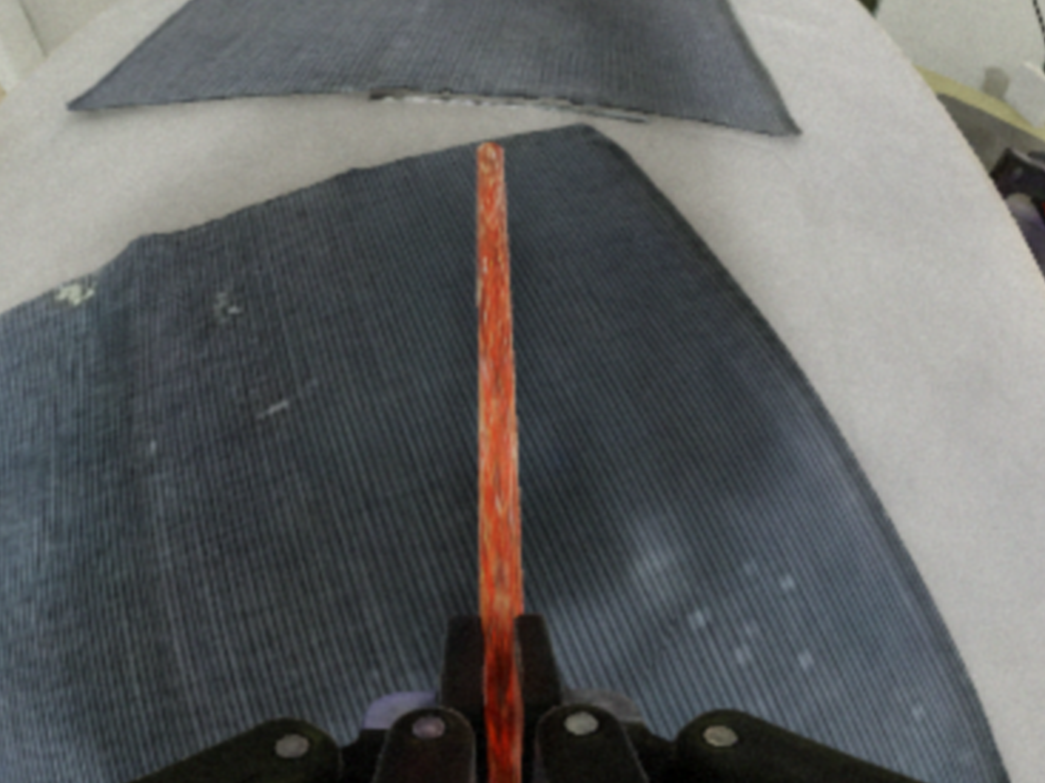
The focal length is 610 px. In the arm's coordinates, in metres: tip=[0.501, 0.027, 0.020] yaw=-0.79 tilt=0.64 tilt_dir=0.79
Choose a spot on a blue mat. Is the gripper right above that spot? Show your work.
Blue mat: at (679, 18)
Where the gripper would land: (499, 667)
Error right in the image ≈ 0.130 m
Error up in the image ≈ 0.395 m
Image right, in the arm's axes = (cos(yaw), sin(yaw)) = (cos(-0.79), sin(-0.79)) = (0.704, -0.710)
Image up, in the arm's axes = (-sin(yaw), cos(yaw)) = (0.710, 0.704)
Move = error right × image right + error up × image up = 0.130 × (0.704, -0.710) + 0.395 × (0.710, 0.704) = (0.372, 0.186) m
New position = tip + move = (0.501, 0.027) + (0.372, 0.186) = (0.873, 0.213) m
Distance to move = √(0.372² + 0.186²) = 0.416 m
Lined up (within 0.02 m)? 0.416 ≥ 0.02, so no
